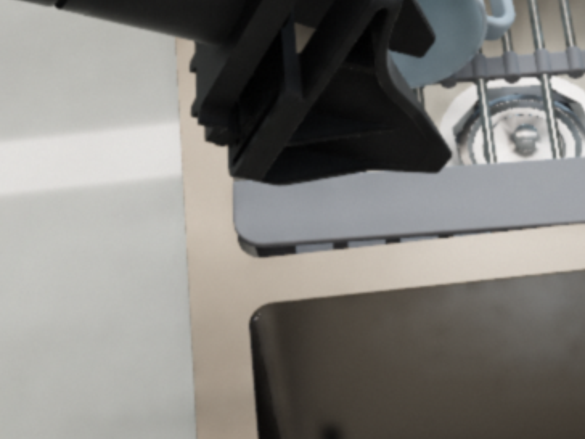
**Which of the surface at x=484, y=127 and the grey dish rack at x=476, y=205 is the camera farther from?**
The surface at x=484, y=127.

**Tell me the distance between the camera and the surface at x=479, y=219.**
64.7 cm.

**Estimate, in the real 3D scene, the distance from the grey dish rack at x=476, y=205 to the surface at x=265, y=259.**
9.9 cm.

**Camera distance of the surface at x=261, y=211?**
65.7 cm.

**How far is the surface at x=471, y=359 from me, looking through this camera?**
69.1 cm.

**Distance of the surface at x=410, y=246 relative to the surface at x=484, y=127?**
14.4 cm.

